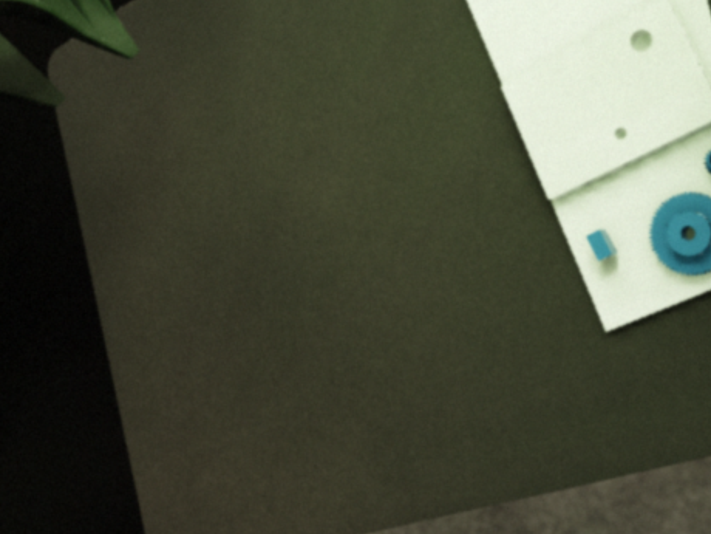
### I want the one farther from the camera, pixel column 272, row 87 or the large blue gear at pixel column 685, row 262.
Pixel column 272, row 87.

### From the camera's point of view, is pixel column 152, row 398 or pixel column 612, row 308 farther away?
Farther: pixel column 152, row 398

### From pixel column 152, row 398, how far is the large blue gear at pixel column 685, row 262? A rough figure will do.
The distance is about 57 centimeters.

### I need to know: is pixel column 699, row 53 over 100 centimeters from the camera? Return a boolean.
false

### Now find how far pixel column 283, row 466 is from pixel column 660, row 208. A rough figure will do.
Somewhere around 44 centimeters.

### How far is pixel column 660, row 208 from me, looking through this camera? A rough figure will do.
The camera is 53 centimeters from pixel column 660, row 208.

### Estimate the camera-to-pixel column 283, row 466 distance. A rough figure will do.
It's roughly 76 centimeters from the lens.

